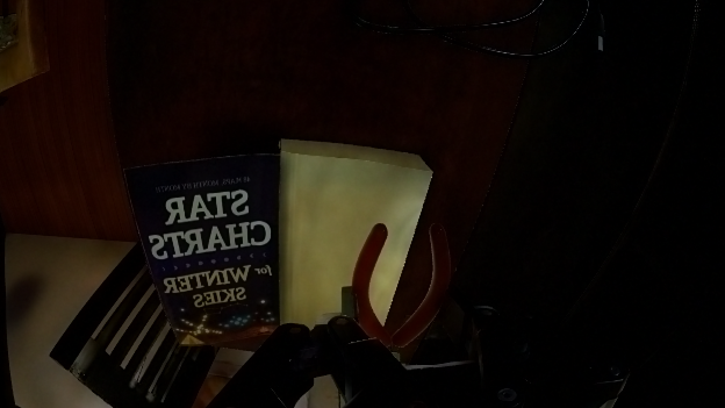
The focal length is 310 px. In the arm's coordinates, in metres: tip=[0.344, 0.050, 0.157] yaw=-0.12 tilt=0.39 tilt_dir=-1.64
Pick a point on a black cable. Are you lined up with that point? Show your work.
Black cable: at (596, 13)
Going straight down, the gripper lands at: (378, 221)
Offset right in the image ≈ 0.175 m
Offset up in the image ≈ 0.186 m
Image right, in the arm's axes = (cos(yaw), sin(yaw)) = (cos(-0.12), sin(-0.12)) = (0.993, -0.120)
Image up, in the arm's axes = (-sin(yaw), cos(yaw)) = (0.120, 0.993)
Move = offset right × image right + offset up × image up = 0.175 × (0.993, -0.120) + 0.186 × (0.120, 0.993) = (0.196, 0.164) m
New position = tip + move = (0.344, 0.050) + (0.196, 0.164) = (0.540, 0.214) m
Length of the move = √(0.196² + 0.164²) = 0.256 m
Lined up (within 0.02 m)? 0.256 ≥ 0.02, so no
